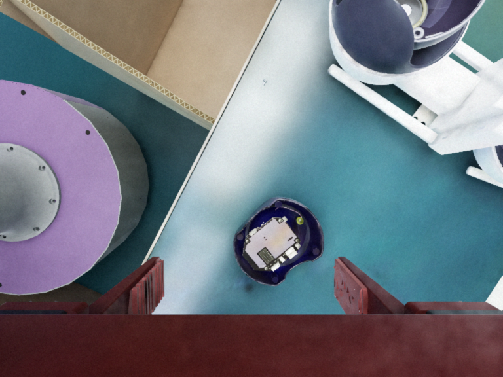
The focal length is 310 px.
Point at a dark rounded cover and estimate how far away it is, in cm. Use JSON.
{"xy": [274, 249], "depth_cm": 36.7}
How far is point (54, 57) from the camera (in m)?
1.052
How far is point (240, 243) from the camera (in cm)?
37.9
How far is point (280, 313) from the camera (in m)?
0.416
